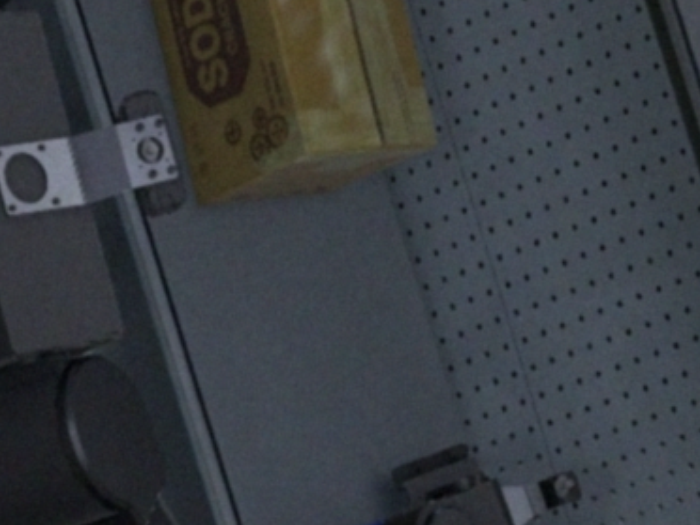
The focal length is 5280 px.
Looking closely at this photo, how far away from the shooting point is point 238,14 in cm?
444.4

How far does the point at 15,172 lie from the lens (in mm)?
3978

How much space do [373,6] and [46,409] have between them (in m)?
0.665

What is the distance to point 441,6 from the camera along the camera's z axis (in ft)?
15.352

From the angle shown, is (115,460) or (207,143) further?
(207,143)

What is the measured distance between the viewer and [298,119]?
4397 mm

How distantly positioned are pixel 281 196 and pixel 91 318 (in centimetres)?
59.4

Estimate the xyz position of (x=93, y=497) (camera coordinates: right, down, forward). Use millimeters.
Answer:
(-192, 176, 3952)

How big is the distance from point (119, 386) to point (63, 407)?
80mm

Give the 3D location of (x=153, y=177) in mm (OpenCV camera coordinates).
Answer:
(-149, -64, 4004)

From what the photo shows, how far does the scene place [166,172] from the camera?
4.010 meters

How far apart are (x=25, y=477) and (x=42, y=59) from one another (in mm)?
323

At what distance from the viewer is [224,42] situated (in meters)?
4.460

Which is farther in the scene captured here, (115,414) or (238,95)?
(238,95)

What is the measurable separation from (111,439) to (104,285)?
0.394 feet

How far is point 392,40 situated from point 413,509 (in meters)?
0.432

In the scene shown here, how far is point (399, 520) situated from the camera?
4.287 metres

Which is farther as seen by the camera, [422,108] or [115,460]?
[422,108]

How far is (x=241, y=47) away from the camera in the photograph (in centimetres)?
444.4

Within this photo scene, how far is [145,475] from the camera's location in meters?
4.001

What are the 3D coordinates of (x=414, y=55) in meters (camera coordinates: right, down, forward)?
(0.055, -0.176, 4.495)
